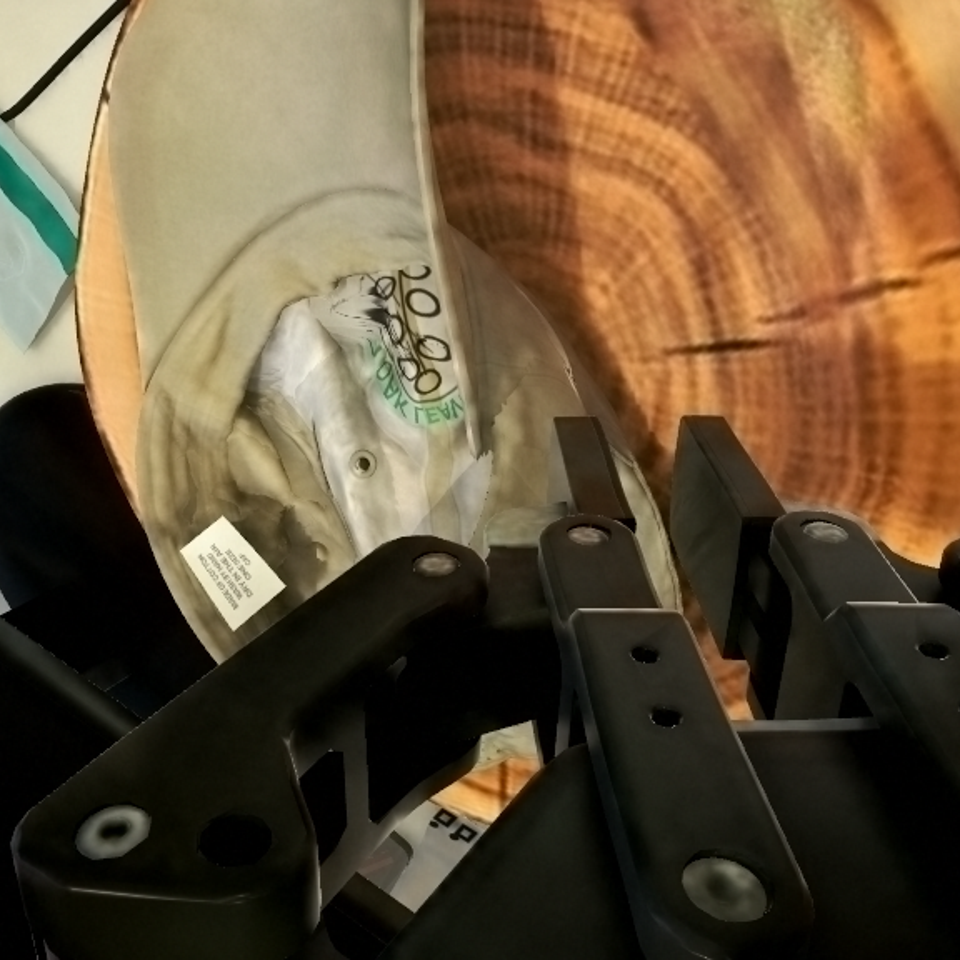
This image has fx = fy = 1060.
1. Could you work out how far sideways the hand has to go to line up with the spot at pixel <129, 195>?
Left: 123 millimetres
2. How far in the gripper's pointing direction does the spot at pixel <129, 195> lie beyond the fingertips?
Around 180 millimetres
